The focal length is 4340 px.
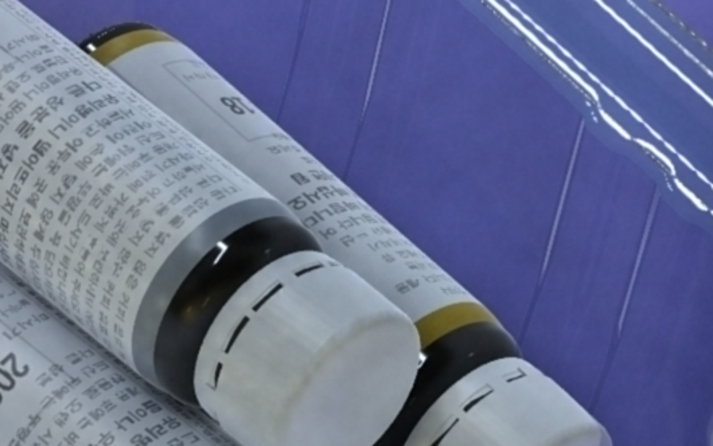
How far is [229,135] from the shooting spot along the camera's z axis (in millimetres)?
481

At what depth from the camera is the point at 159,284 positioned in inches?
17.70

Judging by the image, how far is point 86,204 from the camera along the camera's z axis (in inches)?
17.94

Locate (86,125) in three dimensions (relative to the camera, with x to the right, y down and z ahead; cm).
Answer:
(-2.9, -1.0, 46.1)

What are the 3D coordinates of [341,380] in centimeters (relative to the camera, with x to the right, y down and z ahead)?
(-0.2, 1.6, 44.5)

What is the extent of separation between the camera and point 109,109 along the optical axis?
46.3 cm

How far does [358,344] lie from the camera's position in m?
0.444

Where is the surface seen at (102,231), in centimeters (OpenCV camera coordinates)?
(-2.7, 0.1, 45.4)

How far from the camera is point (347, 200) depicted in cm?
47.8

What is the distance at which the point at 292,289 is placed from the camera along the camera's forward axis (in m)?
0.446

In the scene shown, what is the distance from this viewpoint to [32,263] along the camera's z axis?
462mm

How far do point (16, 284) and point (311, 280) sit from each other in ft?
0.124

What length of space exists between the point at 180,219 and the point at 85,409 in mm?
22

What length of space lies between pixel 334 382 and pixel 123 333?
2.5 cm

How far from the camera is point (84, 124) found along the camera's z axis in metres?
0.461

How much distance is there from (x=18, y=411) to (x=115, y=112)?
0.034 m
